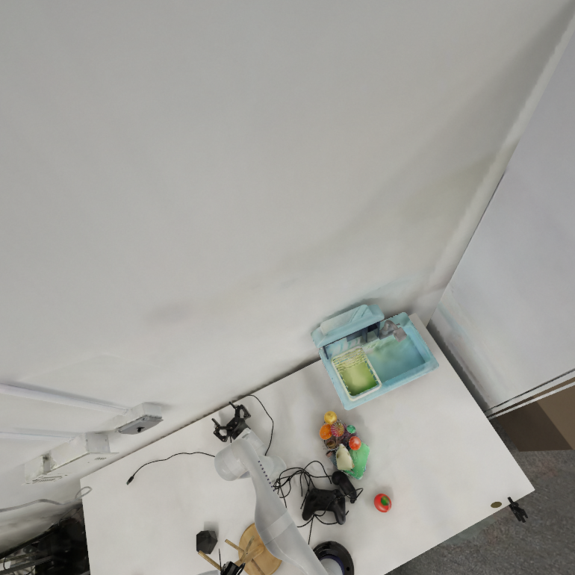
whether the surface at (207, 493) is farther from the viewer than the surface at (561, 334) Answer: Yes
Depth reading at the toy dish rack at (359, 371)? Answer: 1235 millimeters
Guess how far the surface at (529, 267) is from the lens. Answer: 782 millimeters
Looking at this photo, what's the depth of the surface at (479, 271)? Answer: 970 millimeters
